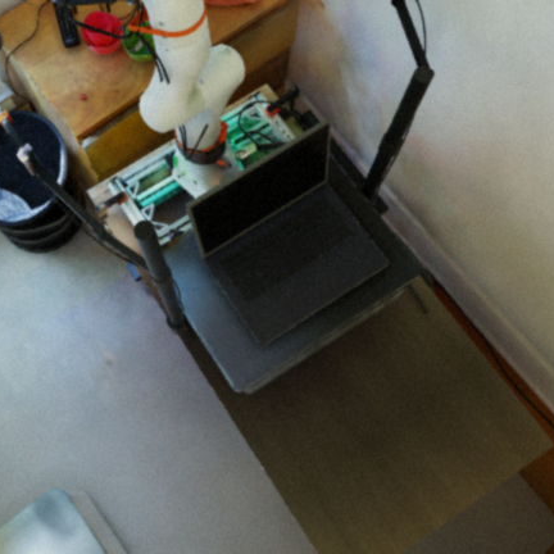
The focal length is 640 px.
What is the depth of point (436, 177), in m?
2.009
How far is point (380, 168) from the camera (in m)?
1.471
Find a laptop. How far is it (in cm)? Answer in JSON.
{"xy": [258, 257], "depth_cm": 146.9}
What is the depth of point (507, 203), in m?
1.782
